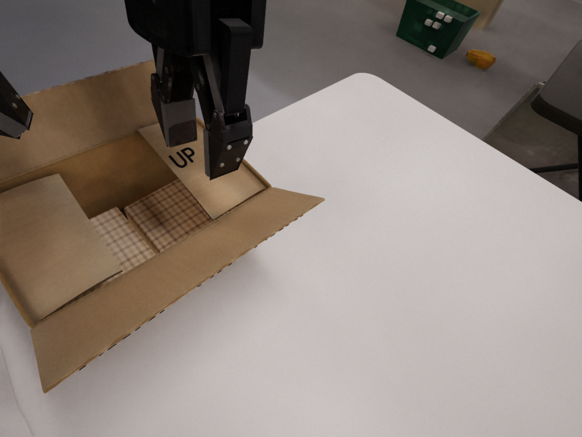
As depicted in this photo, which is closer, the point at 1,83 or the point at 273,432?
the point at 1,83

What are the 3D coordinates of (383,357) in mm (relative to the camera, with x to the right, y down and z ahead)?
(98, 147, 350)

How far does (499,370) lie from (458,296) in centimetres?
8.7

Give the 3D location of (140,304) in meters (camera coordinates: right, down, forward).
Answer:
(-0.096, 0.055, 0.210)

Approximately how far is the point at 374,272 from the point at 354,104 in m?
0.355

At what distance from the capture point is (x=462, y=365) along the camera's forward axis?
1.176ft

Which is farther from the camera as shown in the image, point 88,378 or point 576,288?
point 576,288

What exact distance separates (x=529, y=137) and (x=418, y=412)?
1742 millimetres

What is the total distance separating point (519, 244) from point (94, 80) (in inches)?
22.57

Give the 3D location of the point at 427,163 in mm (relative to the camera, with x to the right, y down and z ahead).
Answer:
(229, -92, 555)

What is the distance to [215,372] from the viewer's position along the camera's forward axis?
1.031ft

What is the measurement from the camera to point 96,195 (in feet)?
1.180

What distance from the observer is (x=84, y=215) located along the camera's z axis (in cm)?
27.9

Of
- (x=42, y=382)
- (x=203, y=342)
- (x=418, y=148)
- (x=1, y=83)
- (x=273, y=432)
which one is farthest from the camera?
(x=418, y=148)

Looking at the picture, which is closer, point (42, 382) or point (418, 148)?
point (42, 382)

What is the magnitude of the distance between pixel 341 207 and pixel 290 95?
171.9cm

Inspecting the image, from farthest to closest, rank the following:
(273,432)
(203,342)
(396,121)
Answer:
(396,121) > (203,342) > (273,432)

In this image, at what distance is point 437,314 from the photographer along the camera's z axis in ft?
1.280

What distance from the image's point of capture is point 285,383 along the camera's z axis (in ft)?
1.045

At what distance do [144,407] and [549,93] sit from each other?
1192 mm

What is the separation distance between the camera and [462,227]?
0.480m

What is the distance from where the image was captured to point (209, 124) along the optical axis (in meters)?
0.224

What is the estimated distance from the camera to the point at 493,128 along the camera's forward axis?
1.667m
